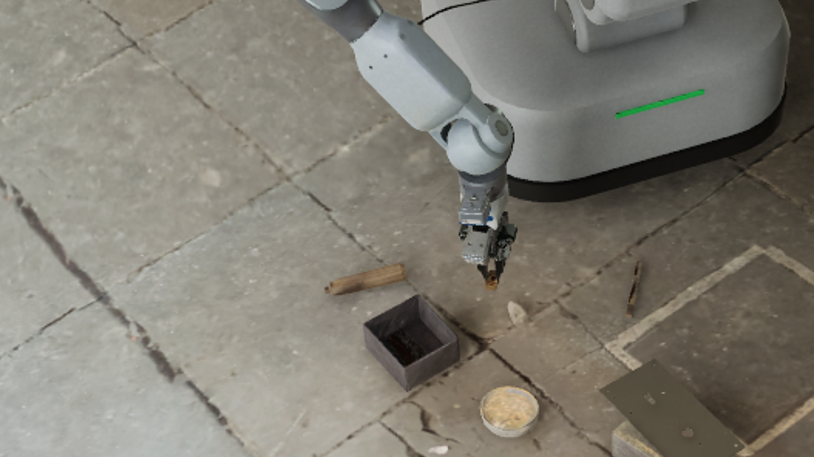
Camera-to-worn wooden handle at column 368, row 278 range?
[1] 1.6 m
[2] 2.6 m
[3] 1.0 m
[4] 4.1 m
2
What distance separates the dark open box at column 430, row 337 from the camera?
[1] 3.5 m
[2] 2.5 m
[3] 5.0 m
2
